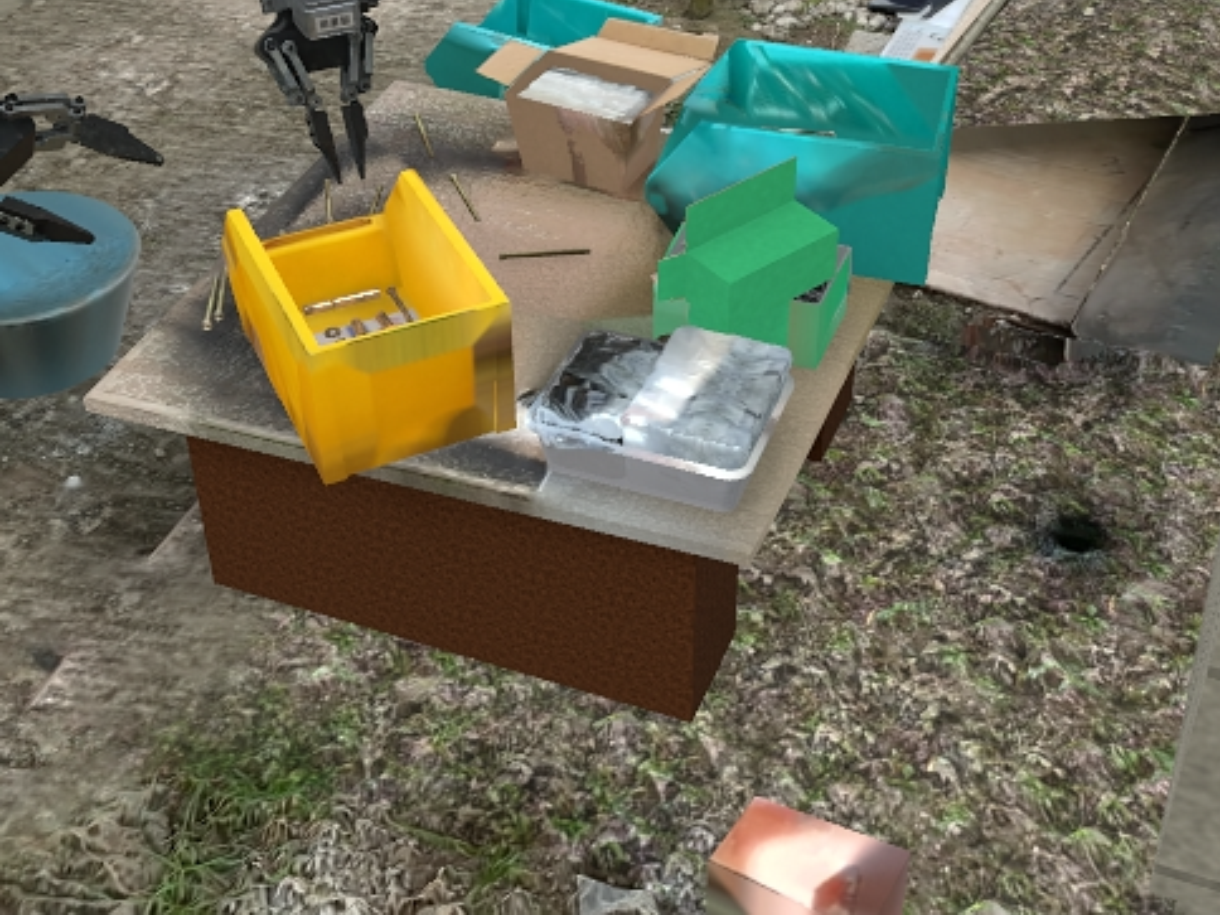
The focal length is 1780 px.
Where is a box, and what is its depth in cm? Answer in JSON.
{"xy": [767, 235], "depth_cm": 133.3}
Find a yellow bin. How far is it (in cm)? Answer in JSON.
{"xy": [333, 389], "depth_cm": 120.2}
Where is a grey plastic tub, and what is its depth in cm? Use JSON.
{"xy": [671, 477], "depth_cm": 123.0}
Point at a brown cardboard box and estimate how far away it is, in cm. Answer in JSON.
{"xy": [586, 149], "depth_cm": 155.3}
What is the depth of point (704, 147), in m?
1.440
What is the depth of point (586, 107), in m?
1.548
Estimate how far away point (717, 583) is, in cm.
135.1
